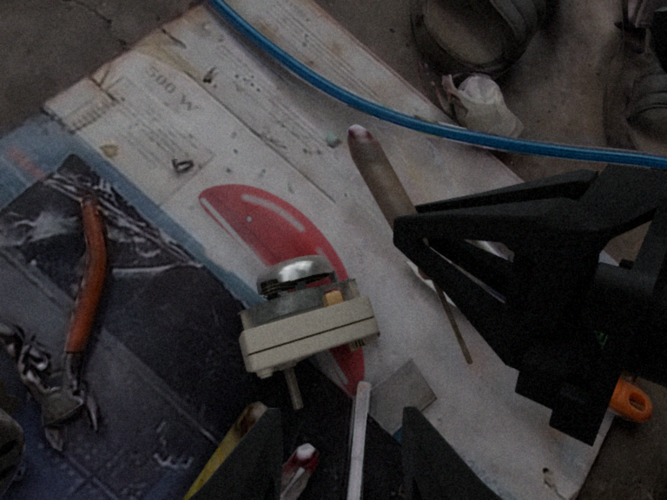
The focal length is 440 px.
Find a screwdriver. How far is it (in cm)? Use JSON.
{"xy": [384, 174], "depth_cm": 20.6}
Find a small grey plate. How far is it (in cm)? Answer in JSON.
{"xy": [387, 413], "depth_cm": 26.0}
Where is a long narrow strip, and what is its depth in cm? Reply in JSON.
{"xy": [356, 479], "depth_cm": 23.9}
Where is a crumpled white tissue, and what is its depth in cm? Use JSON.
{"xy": [474, 106], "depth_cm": 30.8}
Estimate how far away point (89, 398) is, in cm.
22.8
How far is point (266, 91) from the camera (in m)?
0.30
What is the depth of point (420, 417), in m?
0.09
